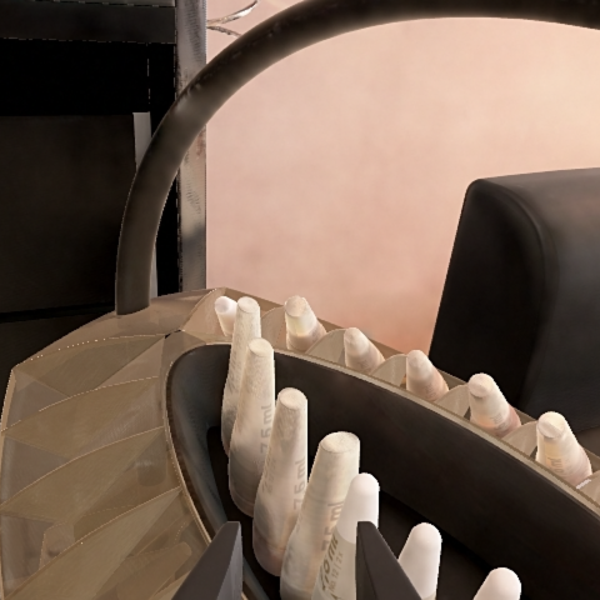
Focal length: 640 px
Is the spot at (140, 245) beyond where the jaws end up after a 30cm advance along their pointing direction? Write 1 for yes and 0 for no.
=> 0
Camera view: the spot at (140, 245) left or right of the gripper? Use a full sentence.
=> The spot at (140, 245) is positioned to the gripper's left.
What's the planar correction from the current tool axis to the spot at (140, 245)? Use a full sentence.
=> Aligning the claw with the spot at (140, 245) in gripper coordinates takes 8.4cm to the left and 1.7cm down.
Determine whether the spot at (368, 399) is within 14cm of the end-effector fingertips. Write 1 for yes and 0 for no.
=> 0
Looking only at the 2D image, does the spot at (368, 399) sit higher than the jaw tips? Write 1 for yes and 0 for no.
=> 1.
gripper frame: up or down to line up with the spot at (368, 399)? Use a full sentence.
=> In the gripper's frame, pointing straight at the spot at (368, 399) requires the gripper to move down.
